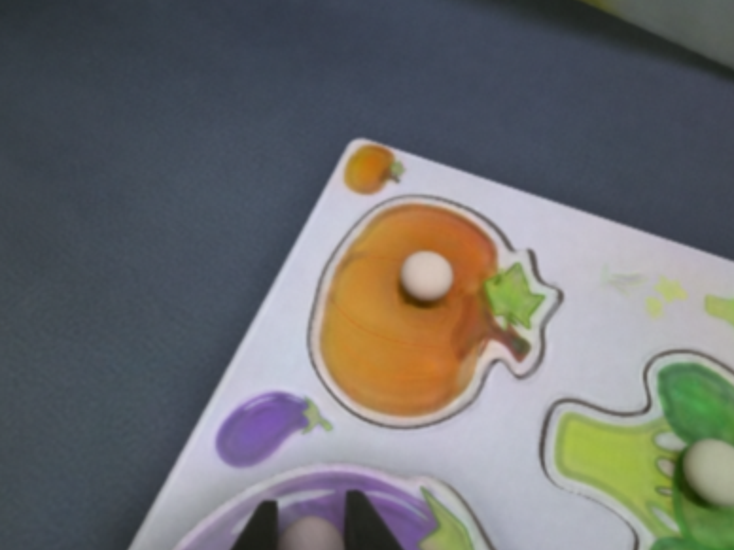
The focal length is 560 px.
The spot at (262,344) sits 5.6 in from the camera.
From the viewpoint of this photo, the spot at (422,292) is 5.7 in away.
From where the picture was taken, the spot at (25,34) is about 8.1 in away.
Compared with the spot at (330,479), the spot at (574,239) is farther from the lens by 1.9 in.
